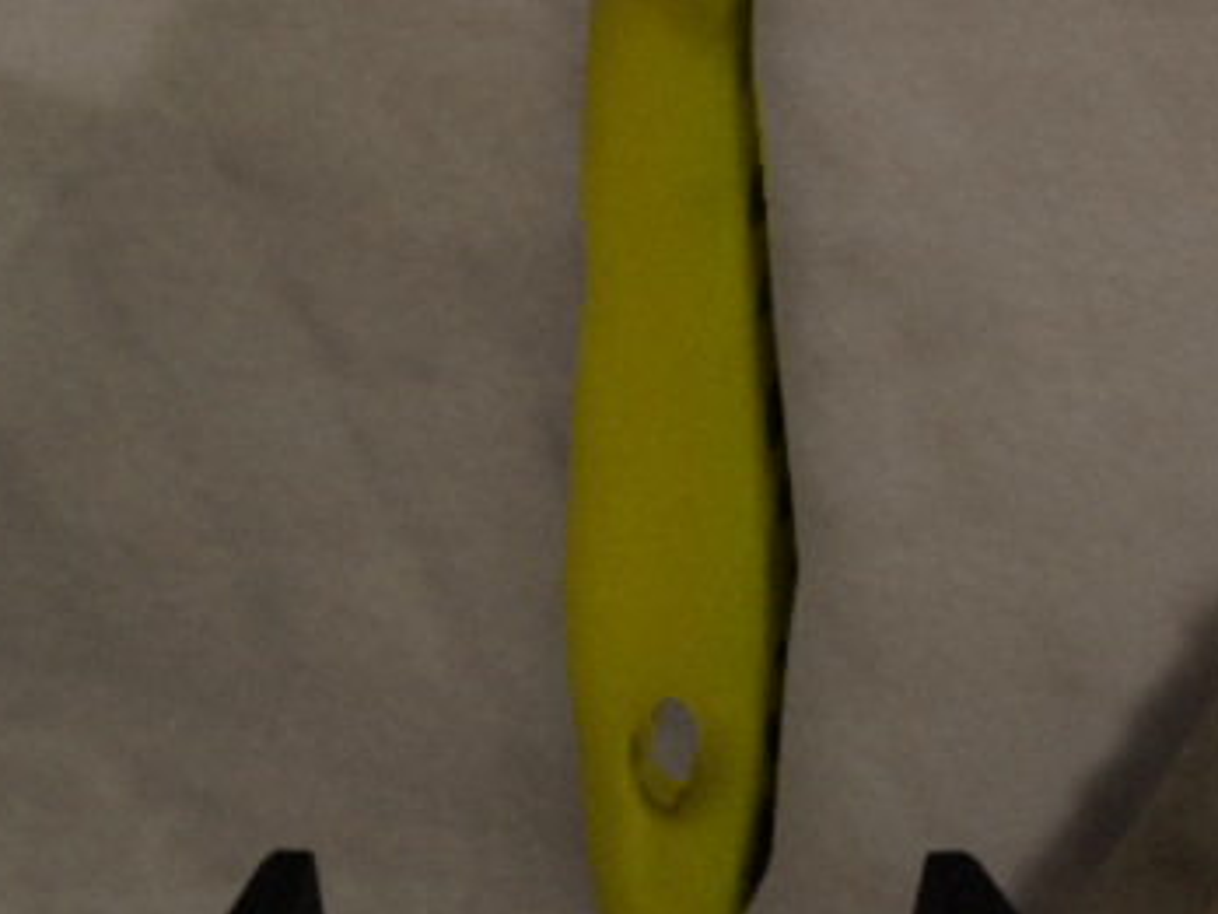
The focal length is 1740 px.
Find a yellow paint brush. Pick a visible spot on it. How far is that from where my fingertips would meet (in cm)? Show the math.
Where the fingertips would meet: at (618, 901), depth: about 12.9 cm
Yellow paint brush: at (642, 527), depth: about 15.9 cm
Ahead = object depth - fingertip depth = 15.9 - 12.9 = 3.0 cm
Right of the fingertips: about 0.3 cm
Down from the fingertips: about -2.9 cm
Distance = sqrt(ahead^2 + right^2 + down^2) = sqrt(3.0^2 + 0.3^2 + (-2.9)^2) = 4.2 cm
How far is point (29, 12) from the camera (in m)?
0.16
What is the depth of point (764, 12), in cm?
16.1
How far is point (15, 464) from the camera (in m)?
0.17
